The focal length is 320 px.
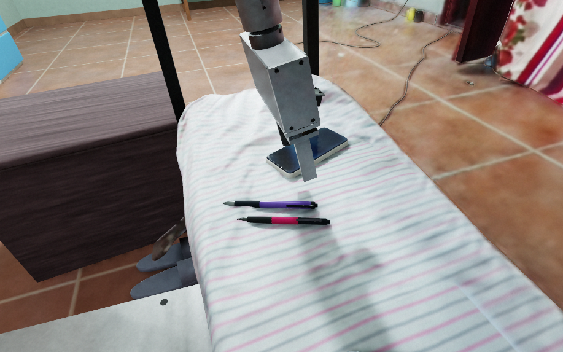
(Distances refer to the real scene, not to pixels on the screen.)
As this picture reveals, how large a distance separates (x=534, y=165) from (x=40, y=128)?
1.740 metres

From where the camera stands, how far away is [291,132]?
0.369m

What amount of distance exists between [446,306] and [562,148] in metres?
1.486

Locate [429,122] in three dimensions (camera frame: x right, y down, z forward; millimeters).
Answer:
(763, -275, 1627)

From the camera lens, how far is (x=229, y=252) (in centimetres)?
42.5

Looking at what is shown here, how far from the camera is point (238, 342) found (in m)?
0.336

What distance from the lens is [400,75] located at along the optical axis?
218.1 cm

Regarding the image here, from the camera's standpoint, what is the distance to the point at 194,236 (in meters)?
0.479

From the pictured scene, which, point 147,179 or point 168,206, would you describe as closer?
point 147,179

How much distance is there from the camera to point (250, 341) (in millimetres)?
336

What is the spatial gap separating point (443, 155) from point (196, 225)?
4.073 feet

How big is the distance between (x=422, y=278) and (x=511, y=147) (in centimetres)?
135.8

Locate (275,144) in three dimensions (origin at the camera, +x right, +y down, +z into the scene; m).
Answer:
(-0.012, -0.064, 0.649)

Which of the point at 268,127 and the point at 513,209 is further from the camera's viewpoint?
the point at 513,209

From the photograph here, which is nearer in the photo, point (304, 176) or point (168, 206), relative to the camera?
point (304, 176)

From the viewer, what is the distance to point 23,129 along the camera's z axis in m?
0.891

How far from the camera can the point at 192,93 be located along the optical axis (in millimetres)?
2124
